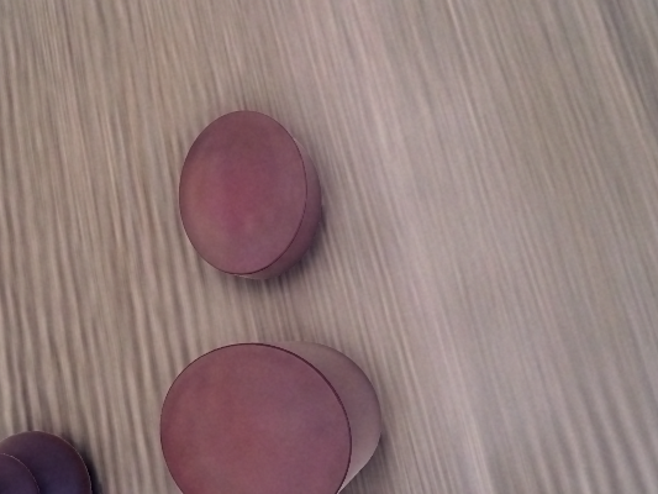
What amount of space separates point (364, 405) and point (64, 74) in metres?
0.13

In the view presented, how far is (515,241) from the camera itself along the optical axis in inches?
6.73

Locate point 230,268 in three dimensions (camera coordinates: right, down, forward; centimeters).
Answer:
(-2.4, 0.5, 16.9)

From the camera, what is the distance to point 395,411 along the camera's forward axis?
0.565 feet

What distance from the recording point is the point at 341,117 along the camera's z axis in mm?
185

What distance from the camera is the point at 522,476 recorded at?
164 mm

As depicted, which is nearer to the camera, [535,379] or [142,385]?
[535,379]

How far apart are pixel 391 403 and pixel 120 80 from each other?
4.72 inches

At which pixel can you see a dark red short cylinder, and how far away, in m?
(258, 227), 0.168 m

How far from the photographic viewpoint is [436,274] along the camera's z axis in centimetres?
17.4

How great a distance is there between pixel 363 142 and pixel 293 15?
4.2cm

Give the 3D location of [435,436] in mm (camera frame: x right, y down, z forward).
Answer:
(26, 46, 170)

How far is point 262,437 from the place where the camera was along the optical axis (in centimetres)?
13.8

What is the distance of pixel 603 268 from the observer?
0.17 meters

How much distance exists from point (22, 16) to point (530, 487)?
197 mm

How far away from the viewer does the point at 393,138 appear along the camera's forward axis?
181 millimetres

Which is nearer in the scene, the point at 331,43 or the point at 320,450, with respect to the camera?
the point at 320,450

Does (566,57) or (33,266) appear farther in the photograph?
(33,266)
